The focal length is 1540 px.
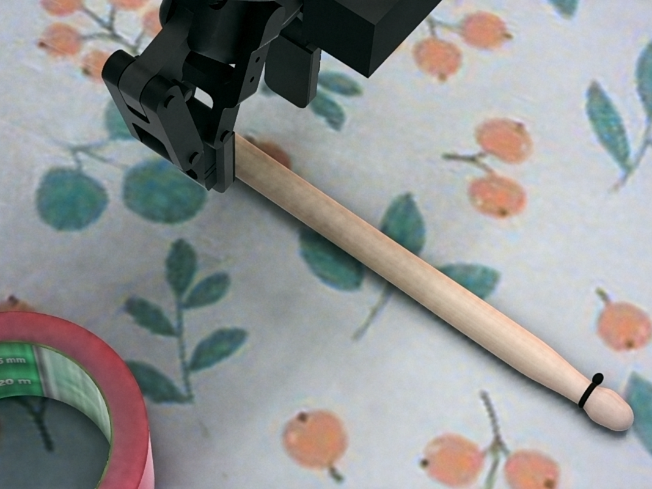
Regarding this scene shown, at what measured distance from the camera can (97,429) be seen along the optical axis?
0.591 metres

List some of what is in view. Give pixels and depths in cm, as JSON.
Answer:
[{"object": "wooden stick", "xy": [338, 223], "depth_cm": 62.8}, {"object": "red tape roll", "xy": [57, 345], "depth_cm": 55.9}]

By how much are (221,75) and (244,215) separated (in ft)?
0.337

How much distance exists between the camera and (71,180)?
648 millimetres

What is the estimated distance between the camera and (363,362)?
61.2 cm

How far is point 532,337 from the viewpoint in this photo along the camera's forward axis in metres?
0.606

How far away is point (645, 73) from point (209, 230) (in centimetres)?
21.4

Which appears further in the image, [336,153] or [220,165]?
[336,153]

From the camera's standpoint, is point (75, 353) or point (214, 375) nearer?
point (75, 353)

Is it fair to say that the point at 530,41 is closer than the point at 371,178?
No

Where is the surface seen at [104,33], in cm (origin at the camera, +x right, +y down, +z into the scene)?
(-10.0, -9.5, 69.1)

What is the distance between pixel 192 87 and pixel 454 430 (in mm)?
167

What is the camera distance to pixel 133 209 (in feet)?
2.108

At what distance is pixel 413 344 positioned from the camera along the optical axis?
0.618 meters

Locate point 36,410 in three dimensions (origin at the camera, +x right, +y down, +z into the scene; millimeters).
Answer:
(-112, 64, 594)

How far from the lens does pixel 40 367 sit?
574 mm

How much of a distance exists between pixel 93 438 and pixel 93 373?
45 mm

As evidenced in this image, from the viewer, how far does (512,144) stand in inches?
26.41
